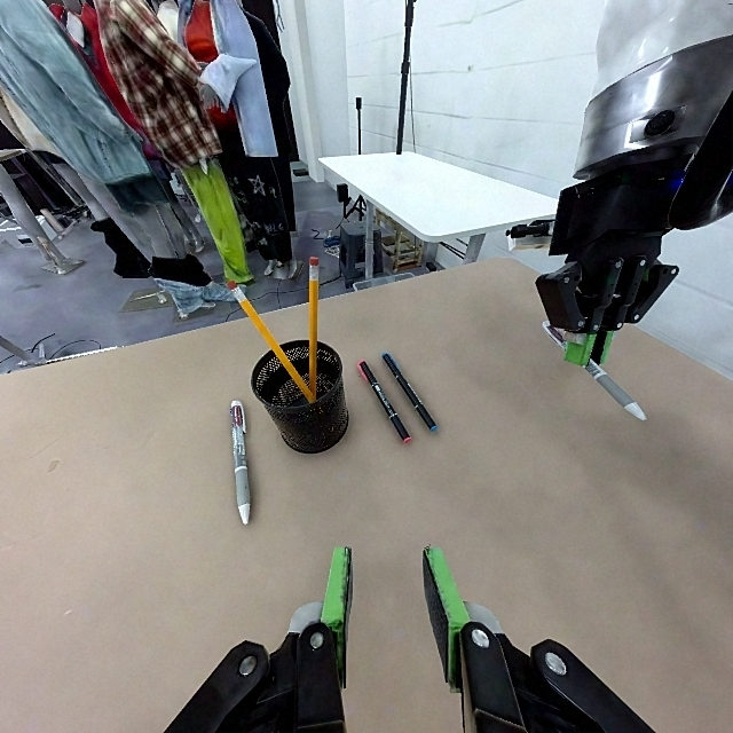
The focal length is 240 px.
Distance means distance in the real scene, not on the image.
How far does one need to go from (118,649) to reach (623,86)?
0.553 metres

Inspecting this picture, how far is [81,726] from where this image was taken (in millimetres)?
154

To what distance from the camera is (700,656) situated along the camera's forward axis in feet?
0.563

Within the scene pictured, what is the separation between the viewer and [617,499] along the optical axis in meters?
0.237

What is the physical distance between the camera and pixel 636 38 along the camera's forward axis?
6.54 inches

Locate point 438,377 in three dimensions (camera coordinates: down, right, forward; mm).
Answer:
(15, 101, 338)

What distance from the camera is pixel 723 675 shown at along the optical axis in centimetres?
16.6

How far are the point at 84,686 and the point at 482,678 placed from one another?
281 millimetres

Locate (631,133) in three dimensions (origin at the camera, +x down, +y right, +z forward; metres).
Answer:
(-0.172, 0.196, 0.176)

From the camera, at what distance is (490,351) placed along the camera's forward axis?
371 mm

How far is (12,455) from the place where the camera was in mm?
268

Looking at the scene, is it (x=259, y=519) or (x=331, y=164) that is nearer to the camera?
(x=259, y=519)

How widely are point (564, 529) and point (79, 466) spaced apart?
0.498 metres

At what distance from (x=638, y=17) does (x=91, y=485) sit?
59.9cm

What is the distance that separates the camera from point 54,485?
0.248 metres

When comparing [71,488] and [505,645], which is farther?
[71,488]

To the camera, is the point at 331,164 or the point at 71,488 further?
the point at 331,164
